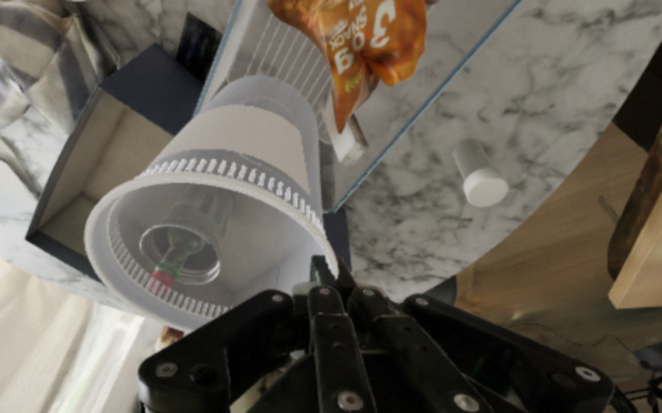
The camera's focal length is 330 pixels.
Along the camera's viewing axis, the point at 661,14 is 35 cm out.
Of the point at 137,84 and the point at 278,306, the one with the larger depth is the point at 137,84.
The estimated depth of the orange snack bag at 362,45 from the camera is 28 cm.
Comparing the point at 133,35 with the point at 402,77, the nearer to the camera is the point at 402,77.
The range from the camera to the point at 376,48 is 29 cm.
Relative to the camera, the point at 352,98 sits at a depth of 30 cm.
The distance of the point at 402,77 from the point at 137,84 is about 22 cm.
